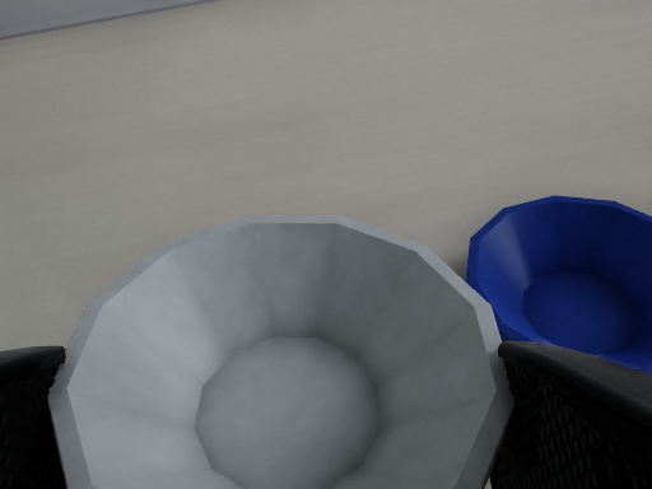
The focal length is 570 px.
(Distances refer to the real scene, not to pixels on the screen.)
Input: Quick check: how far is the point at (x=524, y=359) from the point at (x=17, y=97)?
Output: Approximately 10.9 inches.
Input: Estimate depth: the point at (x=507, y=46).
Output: Approximately 10.5 inches.
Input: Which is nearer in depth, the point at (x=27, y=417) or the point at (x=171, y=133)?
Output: The point at (x=27, y=417).
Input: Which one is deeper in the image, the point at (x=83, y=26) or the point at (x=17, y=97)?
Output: The point at (x=83, y=26).
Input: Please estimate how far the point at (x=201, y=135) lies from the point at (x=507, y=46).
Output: Approximately 5.8 inches.
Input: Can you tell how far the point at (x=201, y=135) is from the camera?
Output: Approximately 9.2 inches.
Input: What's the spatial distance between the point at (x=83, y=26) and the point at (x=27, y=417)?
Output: Approximately 12.4 inches.
